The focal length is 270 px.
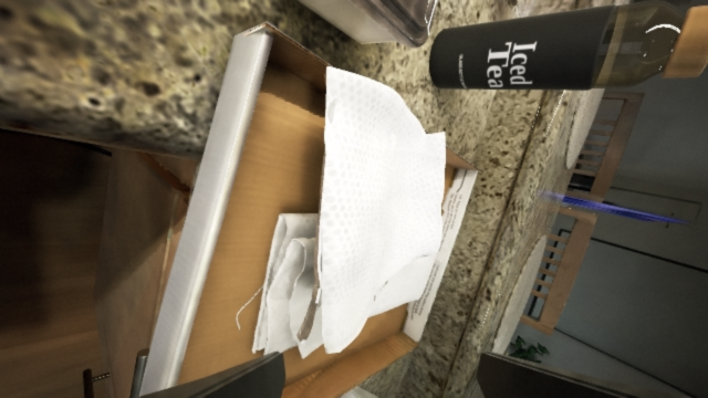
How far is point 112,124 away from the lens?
14.6 cm

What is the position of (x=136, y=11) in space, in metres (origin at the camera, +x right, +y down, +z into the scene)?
(-0.114, -0.098, 0.141)

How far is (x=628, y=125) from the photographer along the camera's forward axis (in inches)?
44.59

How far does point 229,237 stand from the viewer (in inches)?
8.20

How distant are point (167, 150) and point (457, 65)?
30.3cm

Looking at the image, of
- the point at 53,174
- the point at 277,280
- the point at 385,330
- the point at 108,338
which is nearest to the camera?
the point at 277,280

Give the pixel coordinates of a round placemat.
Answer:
(584,105)

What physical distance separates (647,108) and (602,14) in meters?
1.665

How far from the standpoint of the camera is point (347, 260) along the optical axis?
0.589 ft

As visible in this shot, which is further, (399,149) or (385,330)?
(385,330)

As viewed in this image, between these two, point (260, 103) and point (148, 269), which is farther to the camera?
point (148, 269)

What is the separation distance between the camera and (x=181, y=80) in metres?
0.162

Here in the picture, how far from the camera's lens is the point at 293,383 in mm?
315

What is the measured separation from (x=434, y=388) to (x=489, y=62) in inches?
23.65

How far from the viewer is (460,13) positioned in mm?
355

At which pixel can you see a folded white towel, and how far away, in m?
(284, 223), 0.235 m

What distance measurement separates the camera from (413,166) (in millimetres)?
286

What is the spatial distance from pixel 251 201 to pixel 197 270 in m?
0.065

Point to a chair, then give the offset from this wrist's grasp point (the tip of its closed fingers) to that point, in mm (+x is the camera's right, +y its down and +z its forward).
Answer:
(618, 145), offset (1133, -285, 1070)

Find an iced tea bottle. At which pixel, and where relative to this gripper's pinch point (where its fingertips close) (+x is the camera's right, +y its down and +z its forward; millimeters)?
(637, 46), offset (216, -174, 125)

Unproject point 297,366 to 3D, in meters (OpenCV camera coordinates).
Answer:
(-0.066, 0.194, 0.311)
